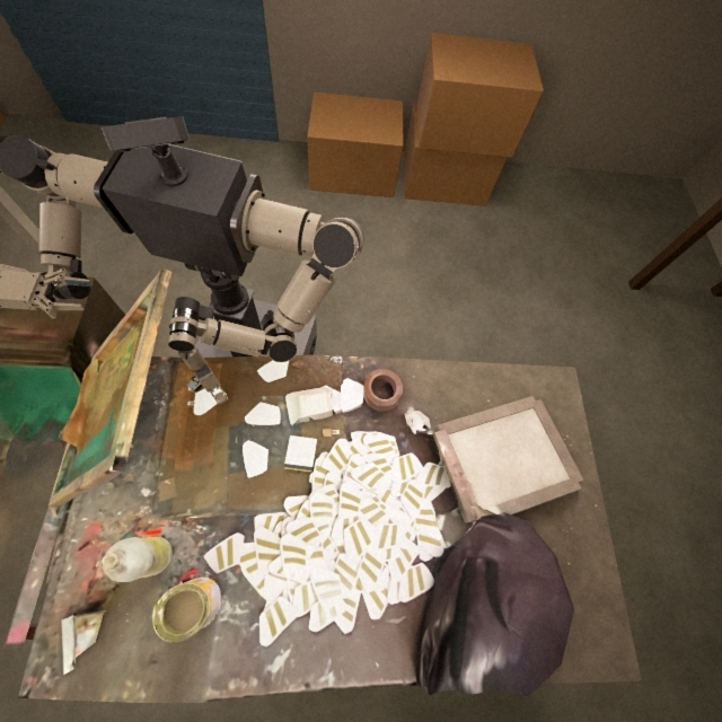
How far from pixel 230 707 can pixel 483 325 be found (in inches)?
84.32

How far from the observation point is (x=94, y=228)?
2.48m

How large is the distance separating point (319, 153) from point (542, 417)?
2.10m

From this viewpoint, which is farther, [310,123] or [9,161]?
[310,123]

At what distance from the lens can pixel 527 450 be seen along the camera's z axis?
1165 millimetres

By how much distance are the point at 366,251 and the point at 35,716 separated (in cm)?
259.9

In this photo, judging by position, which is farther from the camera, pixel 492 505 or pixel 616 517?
pixel 616 517

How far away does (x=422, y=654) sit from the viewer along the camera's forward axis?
953 millimetres

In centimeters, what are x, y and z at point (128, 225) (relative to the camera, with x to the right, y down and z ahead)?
(-64.2, -37.5, 110.9)

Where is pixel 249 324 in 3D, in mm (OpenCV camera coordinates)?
(-447, -148, 1619)

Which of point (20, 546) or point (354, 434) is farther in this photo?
point (20, 546)

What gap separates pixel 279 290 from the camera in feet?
7.82

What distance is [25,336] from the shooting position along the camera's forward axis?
1.61 meters

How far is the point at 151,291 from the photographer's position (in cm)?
90.1

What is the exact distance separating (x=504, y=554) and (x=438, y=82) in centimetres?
220.1

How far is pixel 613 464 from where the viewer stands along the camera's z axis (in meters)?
2.08

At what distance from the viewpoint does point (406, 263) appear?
2.54 meters

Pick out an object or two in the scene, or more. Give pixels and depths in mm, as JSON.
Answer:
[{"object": "framed panel", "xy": [492, 480], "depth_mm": 1121}, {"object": "plastic bottle", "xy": [146, 553], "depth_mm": 878}, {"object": "small white-grey block", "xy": [300, 445], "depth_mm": 1159}, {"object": "open paint can", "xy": [188, 605], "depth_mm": 928}]
